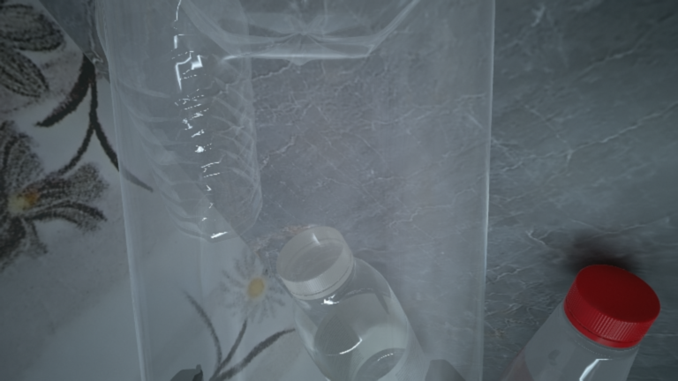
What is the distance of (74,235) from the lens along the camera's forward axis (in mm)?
269

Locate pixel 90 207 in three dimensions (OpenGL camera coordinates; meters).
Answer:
(-0.180, -0.012, -0.277)

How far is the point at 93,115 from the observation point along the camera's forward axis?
0.282 metres

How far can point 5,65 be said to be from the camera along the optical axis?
246 mm

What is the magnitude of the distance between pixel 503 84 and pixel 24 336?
0.310m

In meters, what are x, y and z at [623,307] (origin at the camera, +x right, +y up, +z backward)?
(0.112, -0.046, -0.150)

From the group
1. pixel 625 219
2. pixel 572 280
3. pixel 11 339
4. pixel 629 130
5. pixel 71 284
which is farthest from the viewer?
pixel 71 284

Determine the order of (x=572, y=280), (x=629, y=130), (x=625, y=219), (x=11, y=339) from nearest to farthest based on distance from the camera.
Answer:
1. (x=629, y=130)
2. (x=625, y=219)
3. (x=572, y=280)
4. (x=11, y=339)

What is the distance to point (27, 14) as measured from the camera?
0.256m

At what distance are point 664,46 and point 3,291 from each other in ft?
1.128

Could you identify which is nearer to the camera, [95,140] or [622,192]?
[622,192]

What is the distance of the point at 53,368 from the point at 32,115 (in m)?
0.169

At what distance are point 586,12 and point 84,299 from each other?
32.5cm

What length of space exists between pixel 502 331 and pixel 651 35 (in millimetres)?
185

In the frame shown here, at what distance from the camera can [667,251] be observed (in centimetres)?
15.2

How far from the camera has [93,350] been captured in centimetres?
27.2

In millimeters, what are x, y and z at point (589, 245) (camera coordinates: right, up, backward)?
(109, -24, -166)

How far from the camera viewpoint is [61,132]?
267 millimetres

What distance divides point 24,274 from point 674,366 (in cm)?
37.7

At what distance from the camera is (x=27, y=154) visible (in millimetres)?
252

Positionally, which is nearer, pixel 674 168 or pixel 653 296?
pixel 674 168

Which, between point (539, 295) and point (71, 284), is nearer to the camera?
point (539, 295)

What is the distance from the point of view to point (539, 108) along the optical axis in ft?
0.446
